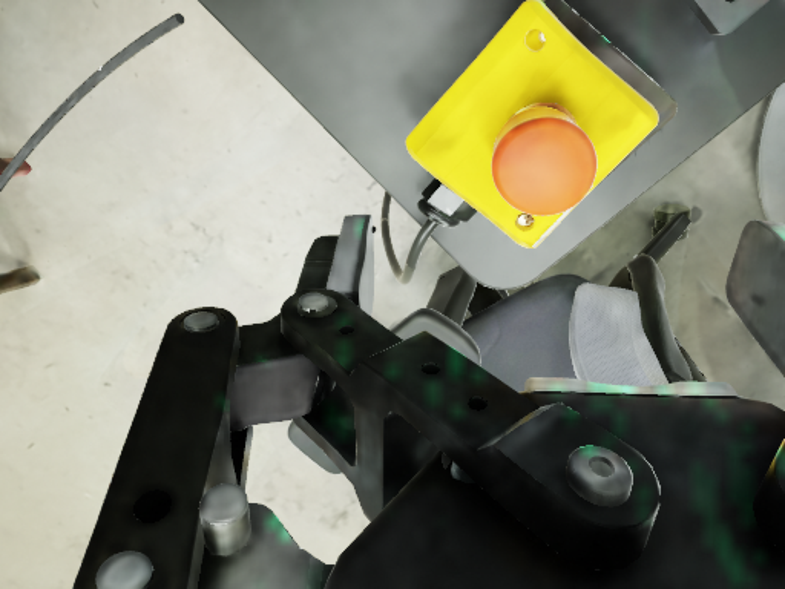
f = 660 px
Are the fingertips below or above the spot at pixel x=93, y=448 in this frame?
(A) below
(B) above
B
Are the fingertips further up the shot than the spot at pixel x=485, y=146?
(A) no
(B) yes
A
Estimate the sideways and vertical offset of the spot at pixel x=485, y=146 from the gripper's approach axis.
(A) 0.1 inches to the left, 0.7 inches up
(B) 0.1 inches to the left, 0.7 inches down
B
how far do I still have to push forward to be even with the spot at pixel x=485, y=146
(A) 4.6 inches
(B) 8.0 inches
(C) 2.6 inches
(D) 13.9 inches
A
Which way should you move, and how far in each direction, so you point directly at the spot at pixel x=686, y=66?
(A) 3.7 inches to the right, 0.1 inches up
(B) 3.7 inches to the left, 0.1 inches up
A
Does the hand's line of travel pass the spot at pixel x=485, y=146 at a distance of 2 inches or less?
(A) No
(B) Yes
B
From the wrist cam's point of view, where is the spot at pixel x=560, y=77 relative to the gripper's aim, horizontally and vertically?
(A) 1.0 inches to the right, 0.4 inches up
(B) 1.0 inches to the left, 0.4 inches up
A
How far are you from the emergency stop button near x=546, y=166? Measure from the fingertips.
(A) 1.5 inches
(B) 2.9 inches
B
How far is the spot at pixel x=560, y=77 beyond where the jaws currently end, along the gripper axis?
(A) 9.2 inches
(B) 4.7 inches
B
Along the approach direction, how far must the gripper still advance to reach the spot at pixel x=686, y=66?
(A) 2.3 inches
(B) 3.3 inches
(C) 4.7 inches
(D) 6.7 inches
D
